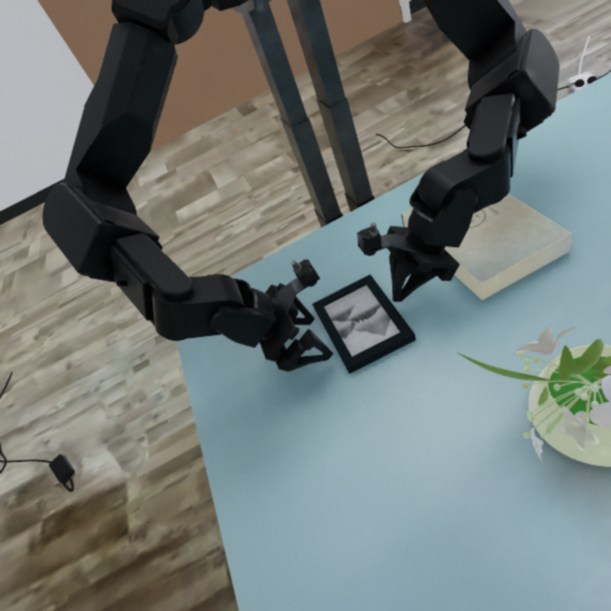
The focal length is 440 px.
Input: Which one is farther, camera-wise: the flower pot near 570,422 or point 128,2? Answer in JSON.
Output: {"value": "point 128,2"}
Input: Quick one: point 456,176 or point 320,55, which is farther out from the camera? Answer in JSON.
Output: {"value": "point 320,55"}
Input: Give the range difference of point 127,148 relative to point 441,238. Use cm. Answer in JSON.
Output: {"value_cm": 10.8}
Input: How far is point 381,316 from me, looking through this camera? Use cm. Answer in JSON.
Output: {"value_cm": 68.3}
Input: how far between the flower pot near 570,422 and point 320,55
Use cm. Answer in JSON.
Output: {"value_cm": 80.4}
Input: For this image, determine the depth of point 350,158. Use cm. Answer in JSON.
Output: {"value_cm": 104.8}
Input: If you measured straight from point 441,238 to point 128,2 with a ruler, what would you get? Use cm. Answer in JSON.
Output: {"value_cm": 54.2}
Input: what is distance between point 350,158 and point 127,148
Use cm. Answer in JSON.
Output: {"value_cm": 54.0}
